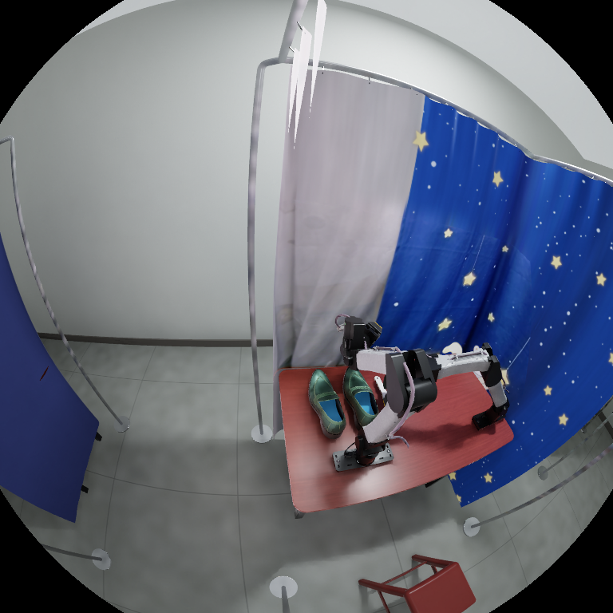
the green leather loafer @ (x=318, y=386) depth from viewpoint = 878 millimeters
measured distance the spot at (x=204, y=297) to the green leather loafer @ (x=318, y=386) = 1279 millimeters
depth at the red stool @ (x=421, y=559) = 670 millimeters
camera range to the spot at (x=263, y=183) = 1391 millimeters
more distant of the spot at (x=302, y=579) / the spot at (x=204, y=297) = the spot at (x=204, y=297)
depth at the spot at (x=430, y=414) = 834 millimeters
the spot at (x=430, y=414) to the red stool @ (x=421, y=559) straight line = 873 millimeters
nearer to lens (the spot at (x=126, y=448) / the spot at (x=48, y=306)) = the spot at (x=48, y=306)
